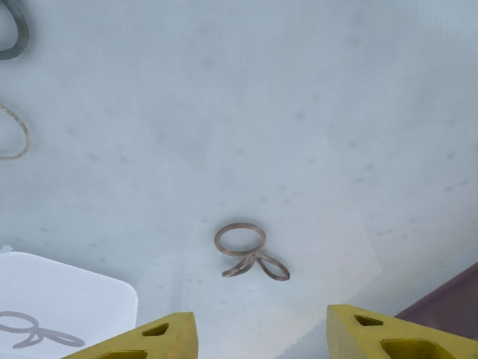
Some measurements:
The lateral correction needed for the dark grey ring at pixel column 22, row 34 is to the left.
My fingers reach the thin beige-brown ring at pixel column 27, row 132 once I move 63 mm left, 51 mm up and 14 mm forward.
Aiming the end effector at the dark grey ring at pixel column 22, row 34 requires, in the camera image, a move up.
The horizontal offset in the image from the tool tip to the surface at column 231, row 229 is 10 mm left.
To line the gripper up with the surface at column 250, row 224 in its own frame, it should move 2 mm left and 13 mm up.
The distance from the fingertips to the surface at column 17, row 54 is 90 mm.
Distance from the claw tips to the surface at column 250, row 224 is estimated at 35 mm.
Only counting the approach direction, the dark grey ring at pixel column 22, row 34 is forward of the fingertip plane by 5 mm.
